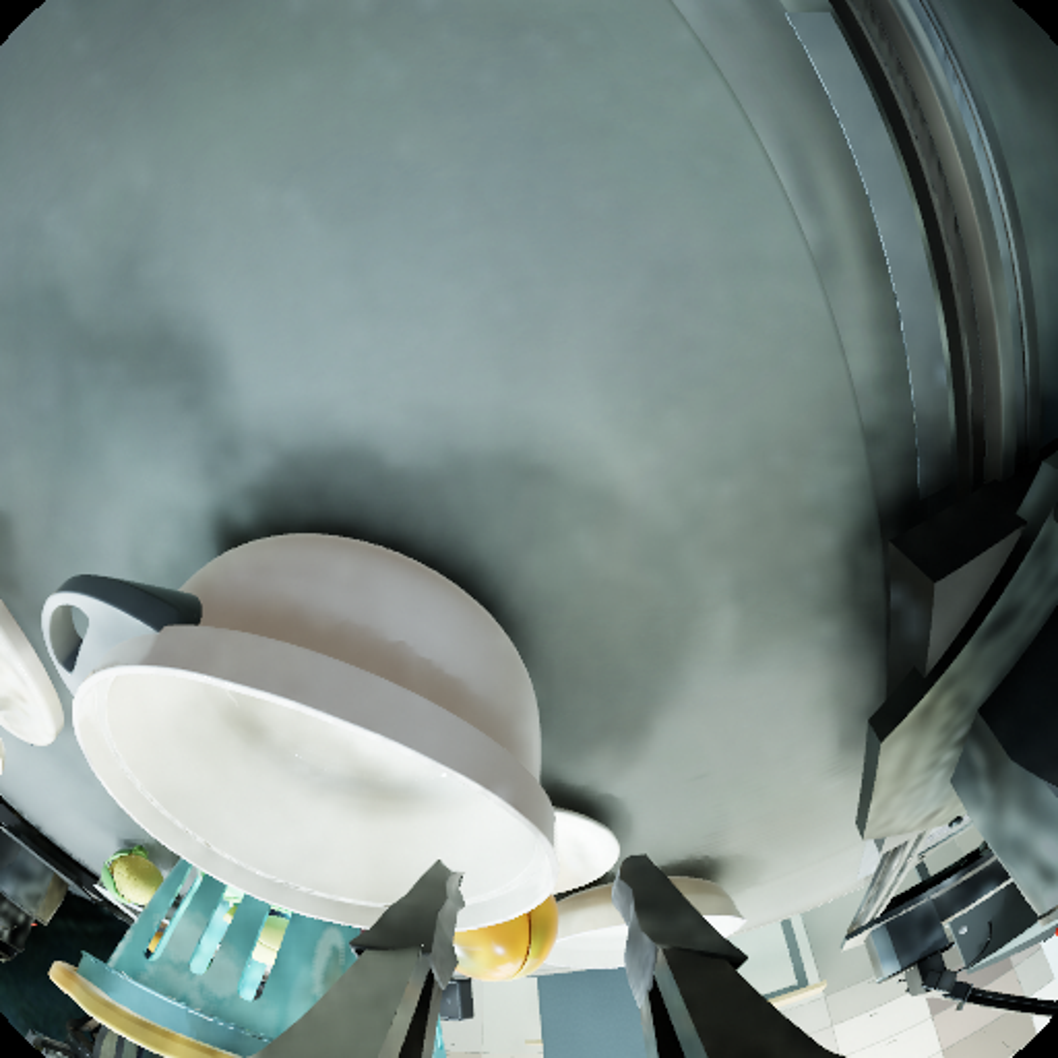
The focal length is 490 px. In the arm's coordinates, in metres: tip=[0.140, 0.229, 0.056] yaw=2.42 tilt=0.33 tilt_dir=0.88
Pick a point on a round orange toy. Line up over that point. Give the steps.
Round orange toy: at (542, 939)
Where the gripper would land: (538, 854)
Error right in the image ≈ 0.003 m
Error up in the image ≈ -0.099 m
Image right, in the arm's axes = (cos(yaw), sin(yaw)) = (cos(2.42), sin(2.42)) = (-0.751, 0.661)
Image up, in the arm's axes = (-sin(yaw), cos(yaw)) = (-0.661, -0.751)
Move = error right × image right + error up × image up = 0.003 × (-0.751, 0.661) + (-0.099) × (-0.661, -0.751) = (0.063, 0.076) m
Target = tip + move = (0.140, 0.229) + (0.063, 0.076) = (0.203, 0.305) m
Length of the move = √(0.063² + 0.076²) = 0.099 m
Lined up before the move (within 0.02 m)? 0.099 ≥ 0.02, so no
